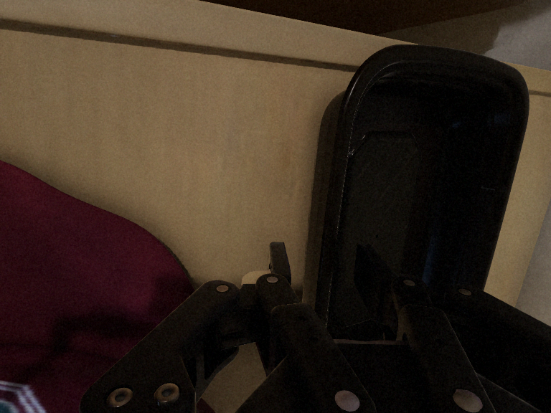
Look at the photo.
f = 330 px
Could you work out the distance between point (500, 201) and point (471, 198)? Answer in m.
Roughly 0.017 metres in a straight line.
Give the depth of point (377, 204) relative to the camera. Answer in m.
Roughly 0.218 metres from the viewpoint.
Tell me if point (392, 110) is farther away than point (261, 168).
yes
